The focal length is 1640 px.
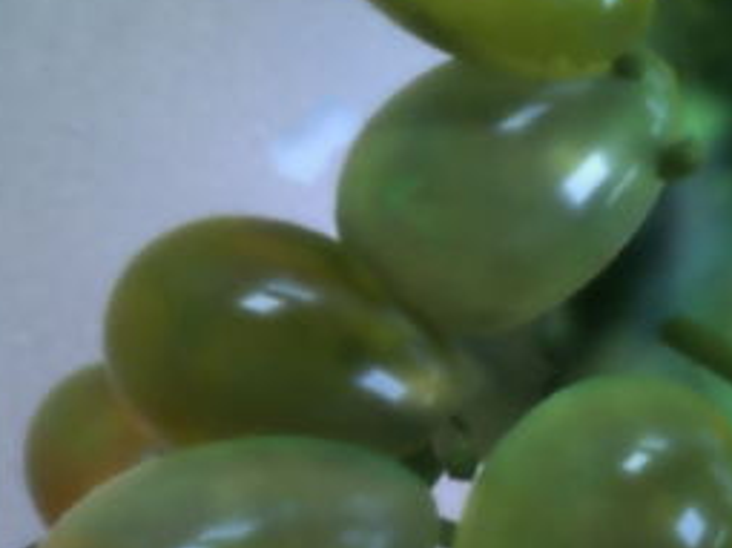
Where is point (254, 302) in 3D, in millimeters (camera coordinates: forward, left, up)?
(97, 7, -2)

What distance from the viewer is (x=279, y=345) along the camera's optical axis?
96mm

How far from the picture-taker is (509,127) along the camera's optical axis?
0.317 ft

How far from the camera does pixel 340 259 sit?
0.10 m

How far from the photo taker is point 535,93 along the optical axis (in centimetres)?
9.7

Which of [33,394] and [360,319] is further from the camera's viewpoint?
[33,394]

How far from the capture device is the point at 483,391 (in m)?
0.12

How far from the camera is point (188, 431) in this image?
0.10 m

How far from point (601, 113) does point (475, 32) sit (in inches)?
0.40

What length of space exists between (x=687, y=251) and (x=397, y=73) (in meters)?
0.18

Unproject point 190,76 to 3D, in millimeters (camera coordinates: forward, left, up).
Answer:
(278, 30, 34)

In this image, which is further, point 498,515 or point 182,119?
point 182,119

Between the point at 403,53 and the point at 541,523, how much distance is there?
0.656 feet

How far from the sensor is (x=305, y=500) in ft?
0.30

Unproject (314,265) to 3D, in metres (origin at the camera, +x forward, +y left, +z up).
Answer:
(0.099, 0.003, 0.001)

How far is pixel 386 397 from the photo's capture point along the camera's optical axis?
9.8 centimetres

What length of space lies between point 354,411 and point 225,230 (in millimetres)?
14

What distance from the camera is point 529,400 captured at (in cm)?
11.7

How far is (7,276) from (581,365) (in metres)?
0.18
